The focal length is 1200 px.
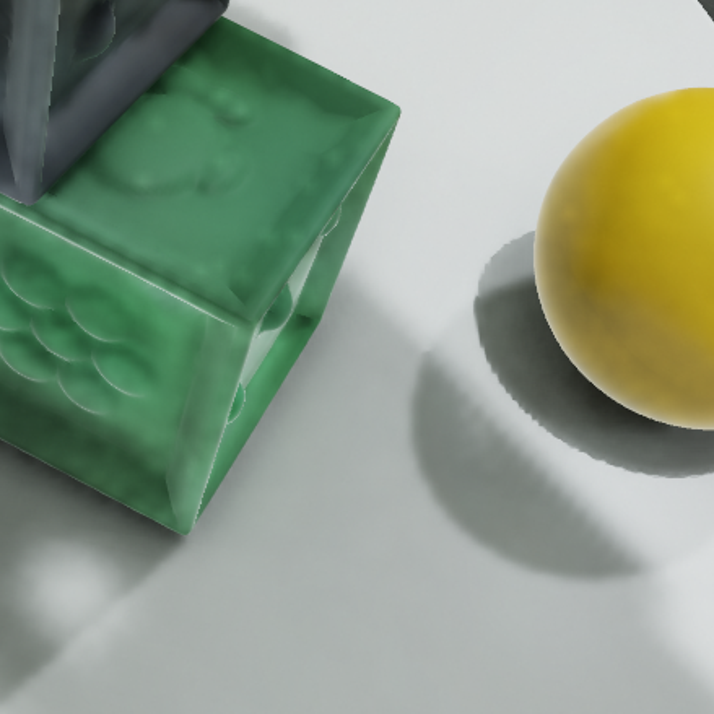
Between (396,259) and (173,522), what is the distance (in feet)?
0.25

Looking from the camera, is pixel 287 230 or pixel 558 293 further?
pixel 558 293

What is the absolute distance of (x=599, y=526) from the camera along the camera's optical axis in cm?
21.0

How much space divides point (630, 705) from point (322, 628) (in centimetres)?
5.0

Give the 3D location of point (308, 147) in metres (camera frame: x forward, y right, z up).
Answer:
(0.175, -0.007, 0.031)

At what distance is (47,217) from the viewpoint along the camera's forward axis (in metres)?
0.15

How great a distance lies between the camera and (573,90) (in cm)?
28.8

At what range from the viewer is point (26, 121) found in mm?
138

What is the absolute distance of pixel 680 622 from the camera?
20.2cm

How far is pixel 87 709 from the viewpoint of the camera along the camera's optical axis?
16.9 cm

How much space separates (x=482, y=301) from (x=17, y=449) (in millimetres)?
94

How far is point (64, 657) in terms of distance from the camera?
0.567ft

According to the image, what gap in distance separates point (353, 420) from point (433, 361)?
0.072 feet

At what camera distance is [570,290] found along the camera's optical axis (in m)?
0.20

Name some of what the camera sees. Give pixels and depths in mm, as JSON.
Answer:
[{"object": "yellow fruit", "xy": [657, 306], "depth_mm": 192}, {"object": "green block", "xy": [18, 314], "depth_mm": 170}]

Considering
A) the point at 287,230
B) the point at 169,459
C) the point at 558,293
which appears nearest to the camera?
the point at 287,230

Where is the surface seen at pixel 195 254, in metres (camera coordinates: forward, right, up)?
(0.156, -0.021, 0.013)

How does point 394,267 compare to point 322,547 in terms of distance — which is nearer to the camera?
point 322,547
